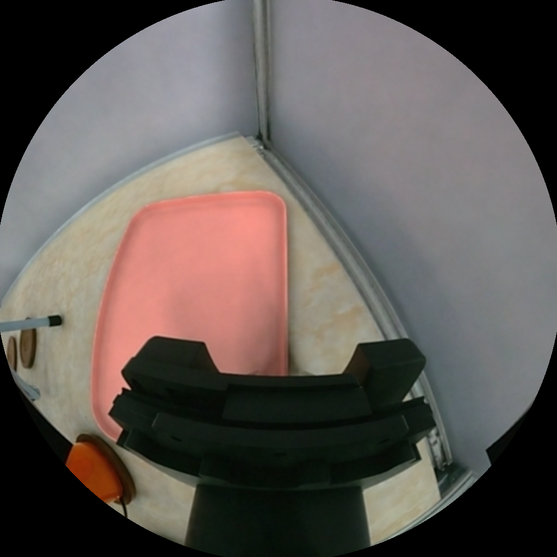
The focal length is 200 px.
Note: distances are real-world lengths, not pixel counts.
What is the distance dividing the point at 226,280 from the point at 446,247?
0.687ft

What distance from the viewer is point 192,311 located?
175mm

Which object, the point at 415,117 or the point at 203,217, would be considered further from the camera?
the point at 203,217

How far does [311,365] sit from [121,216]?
13.89 inches

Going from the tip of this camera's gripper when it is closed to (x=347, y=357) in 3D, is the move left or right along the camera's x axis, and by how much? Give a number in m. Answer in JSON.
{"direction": "right", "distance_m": 0.061}

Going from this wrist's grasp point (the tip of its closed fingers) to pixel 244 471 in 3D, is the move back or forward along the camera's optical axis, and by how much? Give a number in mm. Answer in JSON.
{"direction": "back", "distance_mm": 120}

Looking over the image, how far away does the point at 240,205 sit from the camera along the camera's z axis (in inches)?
9.03

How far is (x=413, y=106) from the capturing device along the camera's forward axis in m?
0.085

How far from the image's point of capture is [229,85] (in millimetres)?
235

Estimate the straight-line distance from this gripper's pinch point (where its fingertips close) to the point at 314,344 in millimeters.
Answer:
41

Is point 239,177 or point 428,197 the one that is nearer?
point 428,197

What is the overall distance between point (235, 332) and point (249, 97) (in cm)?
43.2

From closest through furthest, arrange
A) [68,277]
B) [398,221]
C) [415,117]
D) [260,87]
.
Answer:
[415,117] < [398,221] < [68,277] < [260,87]

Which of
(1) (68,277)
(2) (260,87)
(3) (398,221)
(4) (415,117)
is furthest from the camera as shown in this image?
(2) (260,87)

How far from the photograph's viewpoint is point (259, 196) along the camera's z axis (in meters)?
0.227

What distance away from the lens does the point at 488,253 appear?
8.3cm

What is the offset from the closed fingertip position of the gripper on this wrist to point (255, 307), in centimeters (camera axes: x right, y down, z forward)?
(-2.3, -5.2, 3.0)

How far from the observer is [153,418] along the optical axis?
3.0 cm

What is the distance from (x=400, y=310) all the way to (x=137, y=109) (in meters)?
0.544

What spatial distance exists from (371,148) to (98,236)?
1.369ft

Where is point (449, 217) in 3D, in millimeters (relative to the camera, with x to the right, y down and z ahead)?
(139, -49, 110)

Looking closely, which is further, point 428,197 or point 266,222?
point 266,222

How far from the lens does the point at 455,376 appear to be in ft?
0.445

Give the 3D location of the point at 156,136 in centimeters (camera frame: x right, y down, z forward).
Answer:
(-24.3, -28.3, 26.4)

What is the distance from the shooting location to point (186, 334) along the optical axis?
16.6 cm

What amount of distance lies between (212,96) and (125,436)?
1.496 ft

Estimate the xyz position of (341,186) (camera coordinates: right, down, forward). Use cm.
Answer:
(8.6, -12.5, 23.7)
